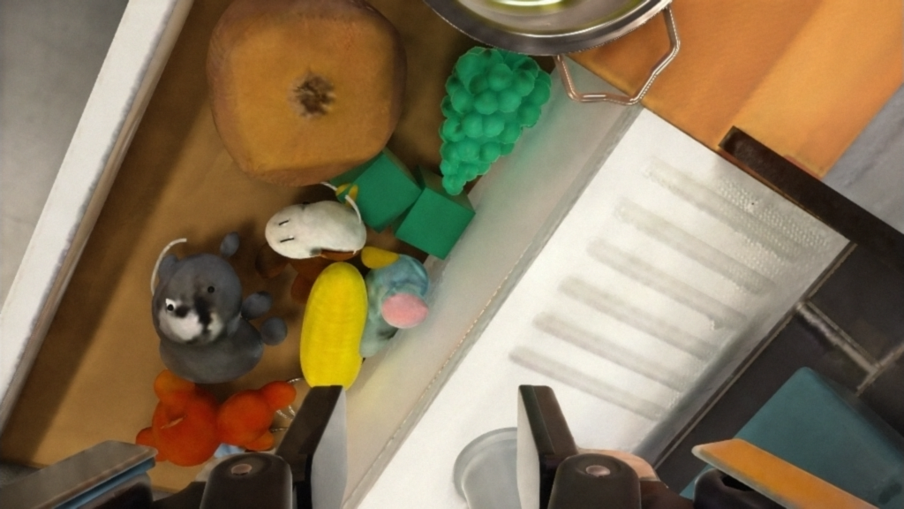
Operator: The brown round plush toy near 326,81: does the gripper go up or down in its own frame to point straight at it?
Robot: up
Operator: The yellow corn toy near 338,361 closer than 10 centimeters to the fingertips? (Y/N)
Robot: N
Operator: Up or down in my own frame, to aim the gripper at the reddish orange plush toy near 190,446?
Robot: down
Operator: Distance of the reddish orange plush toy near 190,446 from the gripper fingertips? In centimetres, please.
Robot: approximately 24.1 centimeters
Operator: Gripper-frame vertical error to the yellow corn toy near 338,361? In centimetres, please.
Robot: down: 5.1 centimeters
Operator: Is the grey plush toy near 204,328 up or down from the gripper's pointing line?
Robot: down
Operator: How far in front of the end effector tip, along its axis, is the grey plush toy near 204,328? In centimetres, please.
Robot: approximately 15.6 centimeters
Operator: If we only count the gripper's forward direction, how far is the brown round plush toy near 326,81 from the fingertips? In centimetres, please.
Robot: approximately 12.5 centimeters
